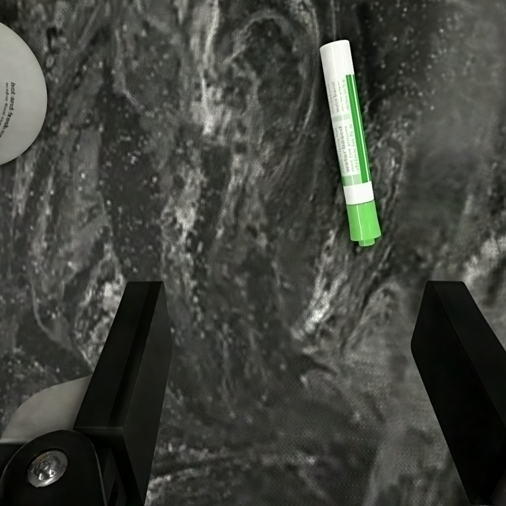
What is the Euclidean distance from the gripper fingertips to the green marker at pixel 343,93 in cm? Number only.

19

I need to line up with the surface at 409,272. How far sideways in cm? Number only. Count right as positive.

9

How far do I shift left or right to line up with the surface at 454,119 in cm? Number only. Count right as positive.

11

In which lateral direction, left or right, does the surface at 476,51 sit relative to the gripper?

right

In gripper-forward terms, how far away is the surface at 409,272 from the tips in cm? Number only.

16

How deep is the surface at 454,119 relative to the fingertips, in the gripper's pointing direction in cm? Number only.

20

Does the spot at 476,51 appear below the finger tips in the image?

no

